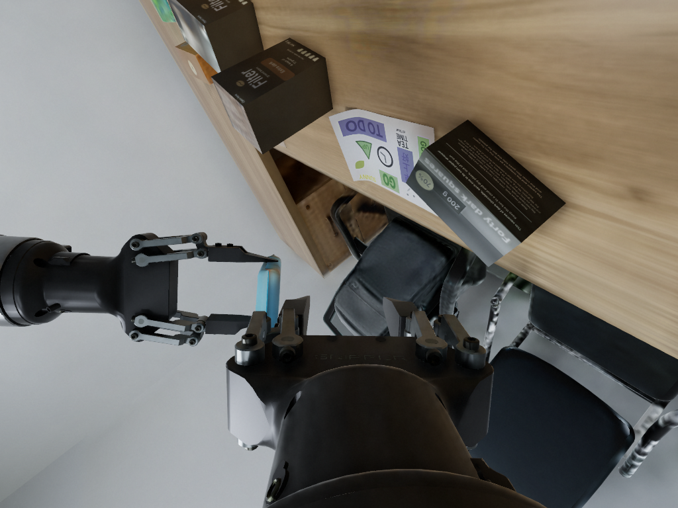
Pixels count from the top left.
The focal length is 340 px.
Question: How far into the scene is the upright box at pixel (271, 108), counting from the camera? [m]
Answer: Along the camera's viewing axis, the upright box at pixel (271, 108) is 0.498 m out.

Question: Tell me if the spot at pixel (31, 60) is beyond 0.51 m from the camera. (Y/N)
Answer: Y

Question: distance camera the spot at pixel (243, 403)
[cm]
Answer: The distance between the lens and the spot at pixel (243, 403) is 11.0 cm.

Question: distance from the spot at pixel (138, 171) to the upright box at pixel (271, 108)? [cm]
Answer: A string stretched from the spot at pixel (138, 171) to the upright box at pixel (271, 108) would measure 114.2 cm.

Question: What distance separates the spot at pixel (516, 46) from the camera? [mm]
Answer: The spot at pixel (516, 46) sits 280 mm from the camera.

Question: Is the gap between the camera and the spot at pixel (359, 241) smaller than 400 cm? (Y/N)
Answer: Y

